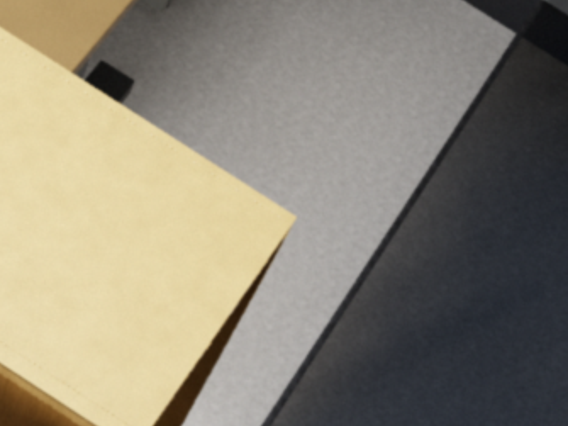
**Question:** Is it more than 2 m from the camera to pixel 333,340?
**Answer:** Yes

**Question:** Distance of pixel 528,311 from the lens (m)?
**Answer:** 3.5 m

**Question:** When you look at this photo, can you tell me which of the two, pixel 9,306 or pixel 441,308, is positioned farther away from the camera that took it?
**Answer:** Pixel 441,308

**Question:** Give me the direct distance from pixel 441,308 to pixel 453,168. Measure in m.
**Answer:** 0.3 m

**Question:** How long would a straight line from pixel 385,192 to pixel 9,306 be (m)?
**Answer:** 1.8 m

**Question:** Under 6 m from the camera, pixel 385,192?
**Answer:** Yes

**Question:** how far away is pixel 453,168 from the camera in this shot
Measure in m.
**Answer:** 3.6 m

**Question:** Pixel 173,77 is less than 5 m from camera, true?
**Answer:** Yes

